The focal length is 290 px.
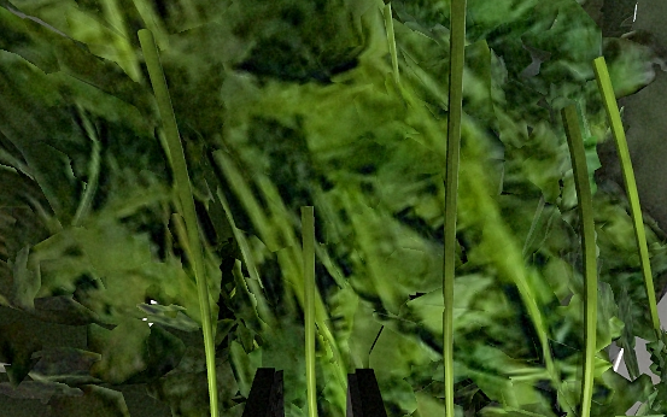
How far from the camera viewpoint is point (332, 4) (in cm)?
8.4

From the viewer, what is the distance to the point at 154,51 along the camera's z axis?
0.298ft

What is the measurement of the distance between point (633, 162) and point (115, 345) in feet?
0.901

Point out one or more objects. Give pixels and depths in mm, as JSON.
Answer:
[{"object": "herb sprig", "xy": [579, 164], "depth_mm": 105}, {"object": "leafy sprig", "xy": [308, 299], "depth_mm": 97}, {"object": "green herb stem", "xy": [202, 286], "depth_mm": 96}]

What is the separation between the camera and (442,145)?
0.097 metres

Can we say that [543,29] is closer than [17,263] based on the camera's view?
No

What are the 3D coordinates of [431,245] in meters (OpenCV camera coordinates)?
(0.034, 0.014, 0.105)

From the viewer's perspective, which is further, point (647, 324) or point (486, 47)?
point (647, 324)

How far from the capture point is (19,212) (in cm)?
11.0

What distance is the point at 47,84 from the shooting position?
0.090 m

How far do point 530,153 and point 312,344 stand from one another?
109 millimetres

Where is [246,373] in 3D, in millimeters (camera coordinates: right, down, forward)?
(-34, 65, 107)

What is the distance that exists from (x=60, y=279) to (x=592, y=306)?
18.6 centimetres

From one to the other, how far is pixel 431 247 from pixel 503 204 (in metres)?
0.027

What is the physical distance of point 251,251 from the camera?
0.398 feet

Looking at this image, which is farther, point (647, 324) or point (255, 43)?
point (647, 324)

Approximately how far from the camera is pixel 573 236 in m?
0.107

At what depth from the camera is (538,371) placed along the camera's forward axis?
3.96 inches
